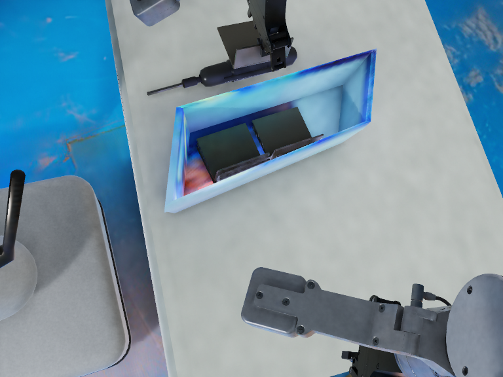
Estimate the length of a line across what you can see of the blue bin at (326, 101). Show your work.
Actual size ~ 12.5 cm
Opposite edges: (251, 85), (285, 166)
Size in the image = sqrt((285 - 251)**2 + (166 - 85)**2) = 88 px
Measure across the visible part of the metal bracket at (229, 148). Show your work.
Actual size ~ 7.9 cm
Opposite edges: (205, 160), (252, 137)
Size in the image = sqrt((252 - 205)**2 + (160 - 137)**2) = 52 px
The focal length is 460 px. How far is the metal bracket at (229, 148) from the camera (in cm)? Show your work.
Depth = focal length * actual size / size in the image = 460 * 7.9 / 52 = 69.9 cm
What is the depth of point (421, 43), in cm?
82.1
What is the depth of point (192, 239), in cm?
63.2
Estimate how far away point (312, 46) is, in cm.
77.2
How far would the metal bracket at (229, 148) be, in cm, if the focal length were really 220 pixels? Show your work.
Depth = focal length * actual size / size in the image = 220 * 7.9 / 52 = 33.4 cm
